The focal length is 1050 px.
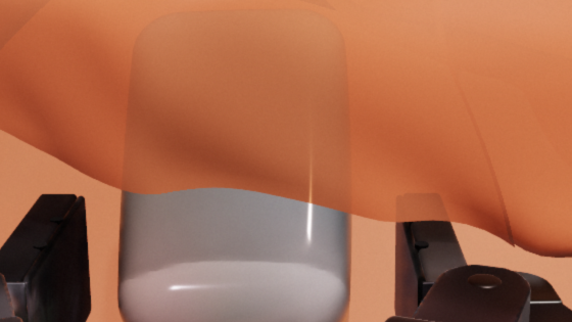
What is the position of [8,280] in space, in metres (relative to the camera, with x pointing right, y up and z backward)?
(-0.037, -0.016, -0.140)

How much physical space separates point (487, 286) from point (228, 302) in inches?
1.83

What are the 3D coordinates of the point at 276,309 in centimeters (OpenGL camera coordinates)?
(-0.1, -2.3, -16.1)

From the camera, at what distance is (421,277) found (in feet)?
0.46

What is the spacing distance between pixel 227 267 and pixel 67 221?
0.084ft

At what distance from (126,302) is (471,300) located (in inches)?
2.38

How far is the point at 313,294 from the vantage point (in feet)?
0.53

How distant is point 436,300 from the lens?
4.95 inches

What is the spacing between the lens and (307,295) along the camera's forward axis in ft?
0.53

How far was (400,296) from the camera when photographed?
0.545 feet

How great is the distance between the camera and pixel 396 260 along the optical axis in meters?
0.17

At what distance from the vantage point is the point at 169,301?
0.528 feet

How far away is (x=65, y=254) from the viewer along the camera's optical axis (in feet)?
0.53

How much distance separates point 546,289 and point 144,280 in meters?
0.06

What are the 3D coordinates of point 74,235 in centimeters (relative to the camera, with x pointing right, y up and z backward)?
(-3.3, -1.2, -16.7)

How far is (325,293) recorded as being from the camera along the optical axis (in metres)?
0.16

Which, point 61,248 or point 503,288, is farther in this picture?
point 61,248

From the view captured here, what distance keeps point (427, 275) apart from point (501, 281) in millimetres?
13
